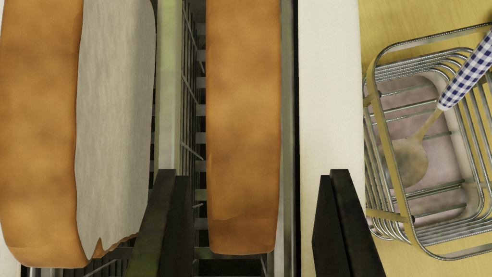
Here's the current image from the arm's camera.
The hand is nearer to either the spoon or the surface at (199,102), and that one is the surface at (199,102).
The hand is nearer to either the surface at (418,115) or the surface at (355,100), and that one is the surface at (355,100).
